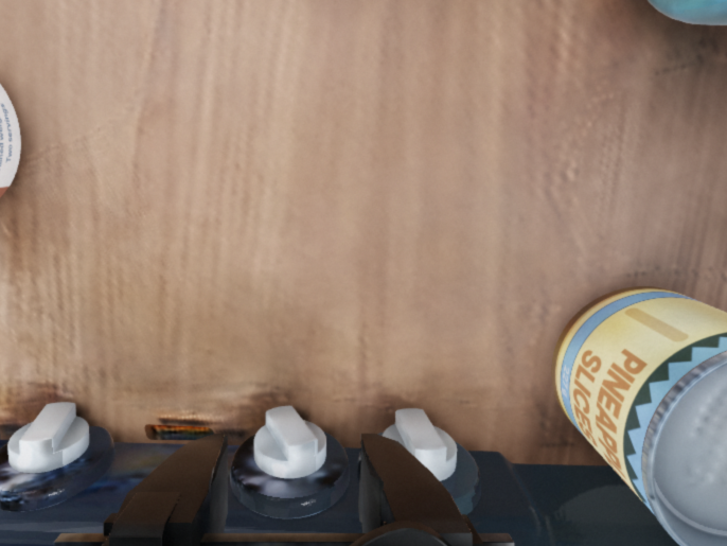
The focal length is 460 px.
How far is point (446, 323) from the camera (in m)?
0.182
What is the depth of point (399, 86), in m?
0.169
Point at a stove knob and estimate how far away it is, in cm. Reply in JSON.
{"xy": [301, 439], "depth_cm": 16.4}
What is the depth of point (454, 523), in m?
0.094
